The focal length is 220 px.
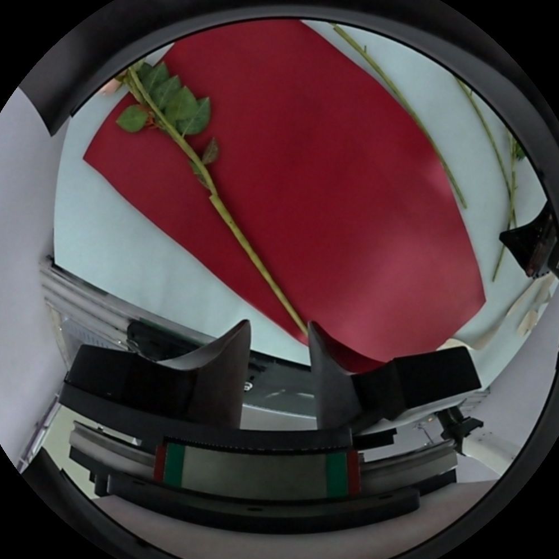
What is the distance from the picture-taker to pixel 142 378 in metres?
0.037

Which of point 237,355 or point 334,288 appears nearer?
point 237,355

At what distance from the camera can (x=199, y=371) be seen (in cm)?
6.4

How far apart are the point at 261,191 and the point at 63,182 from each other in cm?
26.8

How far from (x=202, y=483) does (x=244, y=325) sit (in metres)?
0.111

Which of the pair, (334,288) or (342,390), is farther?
(334,288)

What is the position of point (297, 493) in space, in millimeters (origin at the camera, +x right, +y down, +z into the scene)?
(3, 29, 20)

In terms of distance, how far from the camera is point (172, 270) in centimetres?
23.2

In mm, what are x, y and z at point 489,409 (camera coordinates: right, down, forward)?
(734, 453, 431)

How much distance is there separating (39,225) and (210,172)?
0.310 m

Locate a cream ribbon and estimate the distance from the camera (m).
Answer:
(481, 341), 0.303 m

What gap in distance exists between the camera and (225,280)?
0.755 feet

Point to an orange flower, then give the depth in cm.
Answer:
(173, 114), 13.8 cm

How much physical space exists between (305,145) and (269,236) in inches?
3.74

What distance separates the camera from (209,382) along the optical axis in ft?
0.234

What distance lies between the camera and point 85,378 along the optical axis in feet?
0.098

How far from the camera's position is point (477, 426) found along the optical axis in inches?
10.68

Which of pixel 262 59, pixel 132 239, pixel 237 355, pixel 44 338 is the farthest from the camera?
pixel 44 338

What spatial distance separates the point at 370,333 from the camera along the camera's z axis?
0.275 meters
